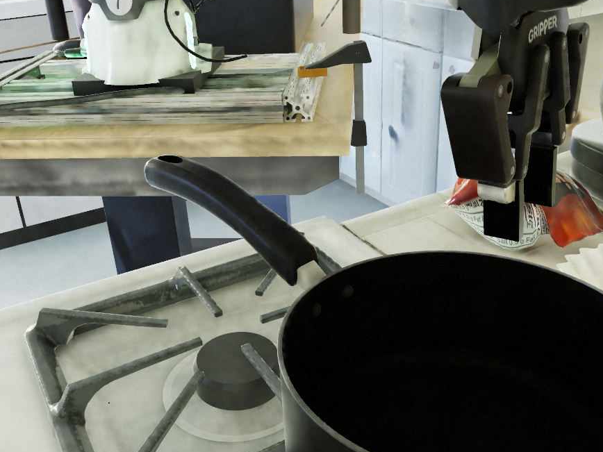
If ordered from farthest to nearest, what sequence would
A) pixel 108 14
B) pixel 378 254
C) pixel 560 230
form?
pixel 108 14, pixel 378 254, pixel 560 230

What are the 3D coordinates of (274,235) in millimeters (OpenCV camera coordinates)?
(-16, 5, 403)

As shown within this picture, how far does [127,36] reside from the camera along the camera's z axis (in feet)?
2.879

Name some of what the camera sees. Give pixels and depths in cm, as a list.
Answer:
- stove grate (55, 390): 46.2 cm

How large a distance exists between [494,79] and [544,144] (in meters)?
0.110

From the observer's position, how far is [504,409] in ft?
1.322

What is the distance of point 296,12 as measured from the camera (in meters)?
1.200

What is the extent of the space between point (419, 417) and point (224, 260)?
0.283 metres

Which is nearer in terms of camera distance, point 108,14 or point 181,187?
point 181,187

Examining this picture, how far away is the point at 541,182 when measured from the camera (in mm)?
401

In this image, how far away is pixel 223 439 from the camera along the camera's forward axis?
0.469 meters

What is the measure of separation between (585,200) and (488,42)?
1.072 ft

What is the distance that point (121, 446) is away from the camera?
464mm

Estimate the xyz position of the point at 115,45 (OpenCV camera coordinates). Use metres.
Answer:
(-0.246, -0.239, 0.885)

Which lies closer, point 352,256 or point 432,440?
point 432,440

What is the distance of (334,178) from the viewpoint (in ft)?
2.851

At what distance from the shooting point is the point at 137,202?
3.138 ft

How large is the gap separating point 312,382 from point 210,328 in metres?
0.198
